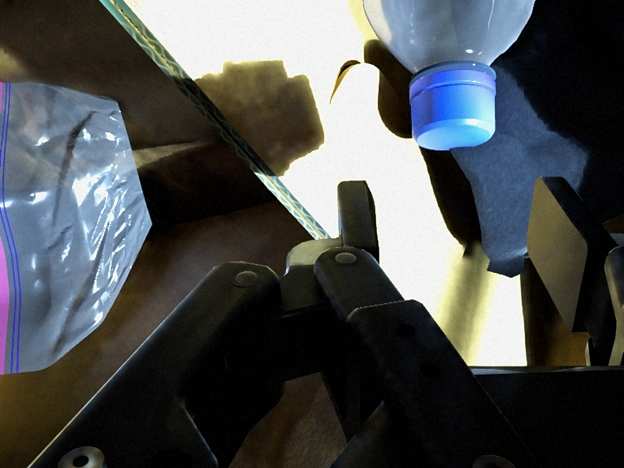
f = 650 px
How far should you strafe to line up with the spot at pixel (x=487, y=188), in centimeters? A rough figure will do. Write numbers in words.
three centimetres to the right
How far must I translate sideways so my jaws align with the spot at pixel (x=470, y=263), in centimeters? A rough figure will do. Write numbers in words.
four centimetres to the right
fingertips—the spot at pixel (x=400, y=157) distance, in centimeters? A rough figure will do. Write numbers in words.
ten centimetres
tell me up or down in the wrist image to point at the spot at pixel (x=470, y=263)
down
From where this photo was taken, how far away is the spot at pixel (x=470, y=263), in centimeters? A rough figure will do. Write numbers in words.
thirty centimetres
